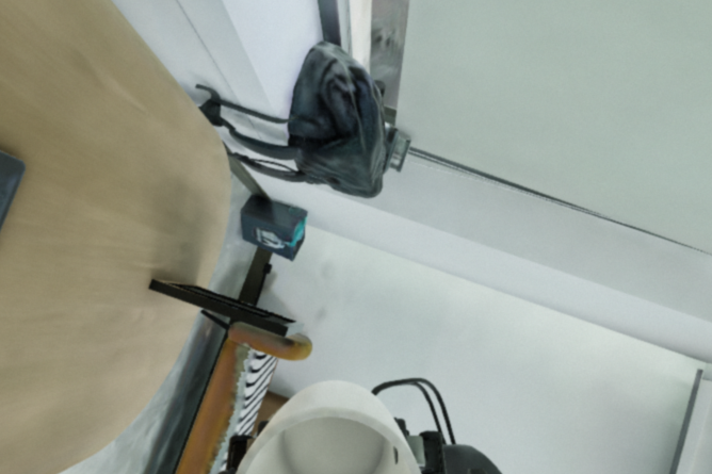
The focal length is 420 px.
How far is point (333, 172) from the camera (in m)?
1.122
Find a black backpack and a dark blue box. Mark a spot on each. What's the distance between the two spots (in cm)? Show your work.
Black backpack: pixel (332, 131), depth ≈ 98.7 cm
Dark blue box: pixel (277, 224), depth ≈ 203.9 cm
Gap in the image plane ≈ 34.5 cm
Depth gap = 203.9 − 98.7 = 105.2 cm
Distance = √(gap in the image plane² + depth gap²) = √(34.5² + 105.2²) = 110.7 cm
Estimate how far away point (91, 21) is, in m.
0.352
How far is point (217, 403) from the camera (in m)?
1.893
